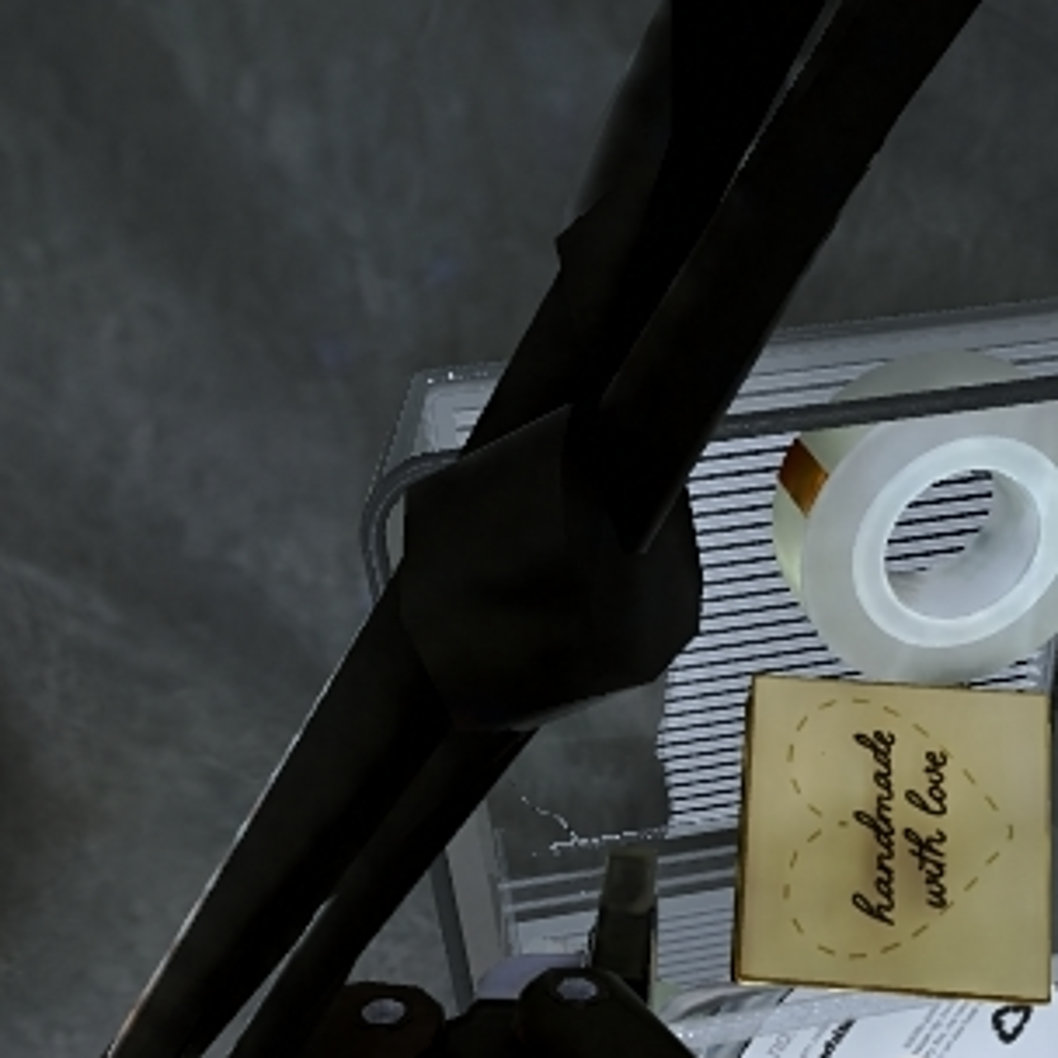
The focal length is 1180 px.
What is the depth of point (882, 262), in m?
0.19
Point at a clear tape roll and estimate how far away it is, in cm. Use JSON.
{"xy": [920, 638], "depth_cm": 19.8}
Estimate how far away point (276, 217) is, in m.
0.17
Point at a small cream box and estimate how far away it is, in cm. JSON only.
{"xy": [875, 861], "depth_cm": 19.4}
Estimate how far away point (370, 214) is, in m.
0.17
